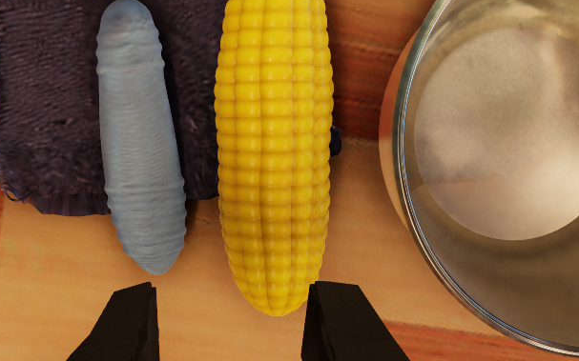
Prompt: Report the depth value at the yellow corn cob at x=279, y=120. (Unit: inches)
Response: ~6.2 in

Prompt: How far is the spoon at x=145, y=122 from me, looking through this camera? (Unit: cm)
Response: ~17.1 cm

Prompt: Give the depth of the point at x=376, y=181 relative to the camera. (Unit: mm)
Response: ~207 mm

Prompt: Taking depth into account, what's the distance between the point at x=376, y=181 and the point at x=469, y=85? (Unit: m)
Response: ~0.044 m

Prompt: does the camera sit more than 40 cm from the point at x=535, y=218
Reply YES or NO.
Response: NO

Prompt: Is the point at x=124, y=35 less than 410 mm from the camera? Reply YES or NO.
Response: YES

